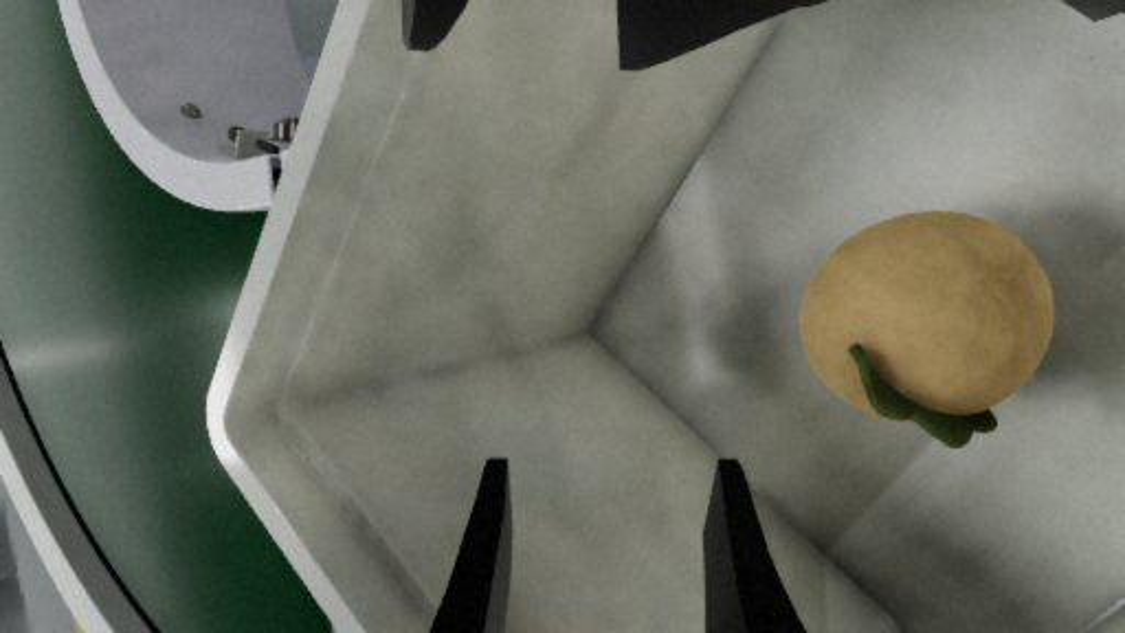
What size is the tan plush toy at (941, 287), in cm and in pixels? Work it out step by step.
Actual size: about 8.1 cm
Opposite edges: (877, 417), (977, 216)
Apparent size = sqrt((977 - 877)^2 + (417 - 216)^2) = 225 px
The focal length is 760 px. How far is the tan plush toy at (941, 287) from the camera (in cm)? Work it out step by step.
Depth = focal length * actual size / apparent size = 760 * 8.1 / 225 = 27.4 cm
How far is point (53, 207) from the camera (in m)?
0.89
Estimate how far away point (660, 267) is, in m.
0.41
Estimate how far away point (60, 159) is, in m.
0.86
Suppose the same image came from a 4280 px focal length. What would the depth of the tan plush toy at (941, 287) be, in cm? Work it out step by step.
Depth = focal length * actual size / apparent size = 4280 * 8.1 / 225 = 154.1 cm
